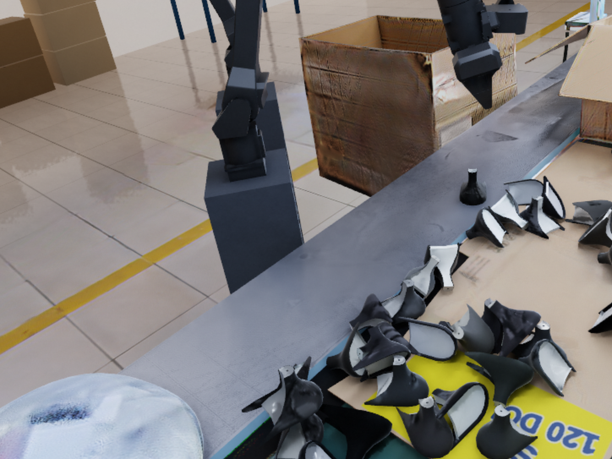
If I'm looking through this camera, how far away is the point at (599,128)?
105.1 centimetres.
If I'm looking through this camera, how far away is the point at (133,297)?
226.6 centimetres.
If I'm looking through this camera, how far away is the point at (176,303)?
218.6 centimetres.
